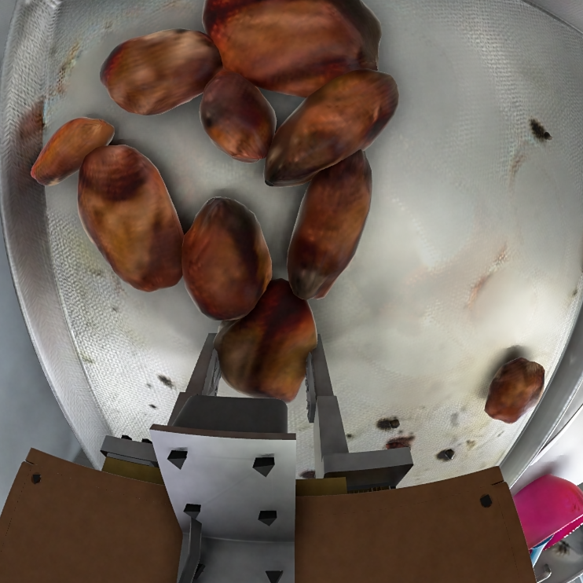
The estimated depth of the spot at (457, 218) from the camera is 12.5cm.
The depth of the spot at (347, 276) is 13.8cm.
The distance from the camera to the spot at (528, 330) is 14.6cm.
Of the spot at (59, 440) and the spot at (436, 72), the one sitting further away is the spot at (59, 440).
